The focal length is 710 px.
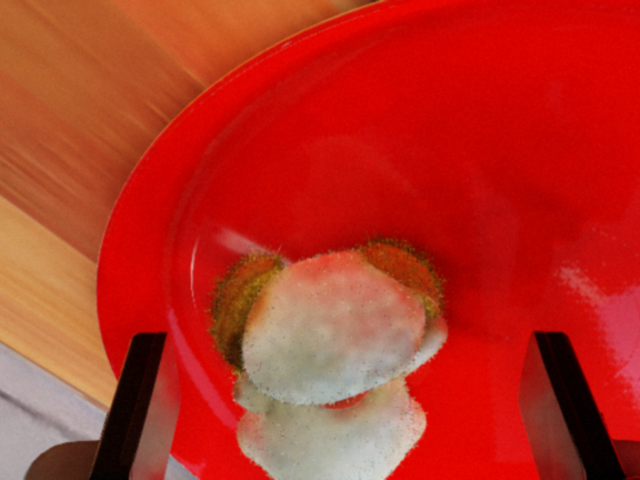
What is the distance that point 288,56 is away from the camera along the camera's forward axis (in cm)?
11.6

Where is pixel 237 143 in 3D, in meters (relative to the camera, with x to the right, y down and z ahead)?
(-0.017, -0.019, 0.143)

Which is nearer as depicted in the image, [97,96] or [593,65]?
[593,65]

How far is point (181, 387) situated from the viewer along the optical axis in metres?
0.189

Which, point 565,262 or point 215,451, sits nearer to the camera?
point 565,262

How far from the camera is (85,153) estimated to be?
154mm

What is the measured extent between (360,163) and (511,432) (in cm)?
9.5

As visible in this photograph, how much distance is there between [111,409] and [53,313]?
7.4 centimetres

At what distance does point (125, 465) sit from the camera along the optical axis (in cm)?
11.7

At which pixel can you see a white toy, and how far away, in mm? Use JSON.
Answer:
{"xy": [351, 367], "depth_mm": 130}

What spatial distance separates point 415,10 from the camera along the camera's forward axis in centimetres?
11.3

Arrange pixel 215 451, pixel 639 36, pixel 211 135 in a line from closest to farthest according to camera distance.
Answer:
pixel 639 36
pixel 211 135
pixel 215 451

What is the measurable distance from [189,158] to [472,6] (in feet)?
0.200

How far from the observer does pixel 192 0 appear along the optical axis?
12.8 cm

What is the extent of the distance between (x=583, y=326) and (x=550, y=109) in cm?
5.6

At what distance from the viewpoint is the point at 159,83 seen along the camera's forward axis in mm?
140

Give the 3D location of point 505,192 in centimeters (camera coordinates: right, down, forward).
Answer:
(3.7, -0.9, 14.0)

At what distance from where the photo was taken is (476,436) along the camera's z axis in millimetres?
195
